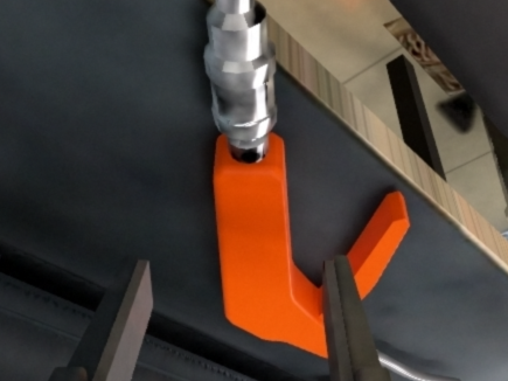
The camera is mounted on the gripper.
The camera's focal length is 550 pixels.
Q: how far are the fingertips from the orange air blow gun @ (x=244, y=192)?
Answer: Looks like 1 in.
